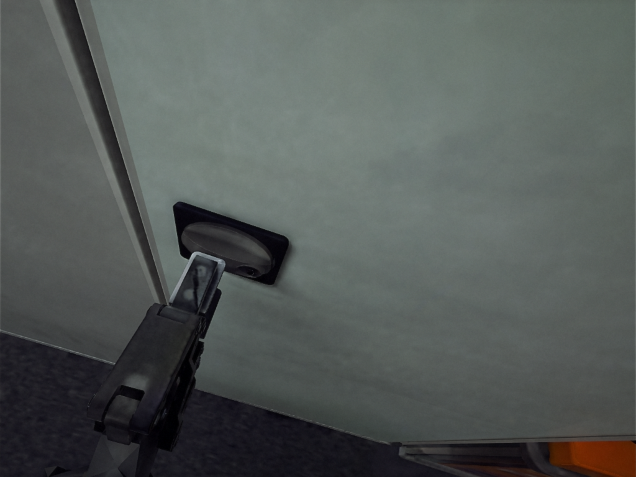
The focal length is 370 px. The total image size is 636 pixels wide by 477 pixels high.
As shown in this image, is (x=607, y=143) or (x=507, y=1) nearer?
(x=507, y=1)

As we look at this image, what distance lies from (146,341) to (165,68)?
0.415ft

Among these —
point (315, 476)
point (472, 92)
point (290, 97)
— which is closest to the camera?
point (472, 92)

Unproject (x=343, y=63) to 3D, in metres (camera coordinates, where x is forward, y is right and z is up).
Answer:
(0.150, 0.010, 0.070)

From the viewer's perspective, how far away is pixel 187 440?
107.6 centimetres

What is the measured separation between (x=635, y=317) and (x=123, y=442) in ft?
1.039

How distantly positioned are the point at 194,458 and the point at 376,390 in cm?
73.3

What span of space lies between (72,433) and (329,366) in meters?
0.898

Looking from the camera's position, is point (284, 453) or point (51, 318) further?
point (284, 453)

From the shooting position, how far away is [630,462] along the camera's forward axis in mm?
644

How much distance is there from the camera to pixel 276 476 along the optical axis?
1087mm

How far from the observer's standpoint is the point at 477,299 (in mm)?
284

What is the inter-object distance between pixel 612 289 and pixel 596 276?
0.019 meters

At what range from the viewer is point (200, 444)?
3.540 ft

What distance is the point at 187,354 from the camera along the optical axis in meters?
0.201

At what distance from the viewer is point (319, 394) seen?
2.486ft

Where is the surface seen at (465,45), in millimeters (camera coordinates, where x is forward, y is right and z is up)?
(134, 53, 69)

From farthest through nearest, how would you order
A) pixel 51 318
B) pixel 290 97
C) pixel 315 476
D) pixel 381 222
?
1. pixel 315 476
2. pixel 51 318
3. pixel 381 222
4. pixel 290 97

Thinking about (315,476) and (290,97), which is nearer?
(290,97)

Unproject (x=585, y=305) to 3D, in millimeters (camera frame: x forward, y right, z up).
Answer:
(257, 183, -46)

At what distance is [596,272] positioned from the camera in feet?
0.735

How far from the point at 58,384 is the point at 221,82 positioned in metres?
1.233

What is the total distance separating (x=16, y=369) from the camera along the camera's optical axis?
1057 mm
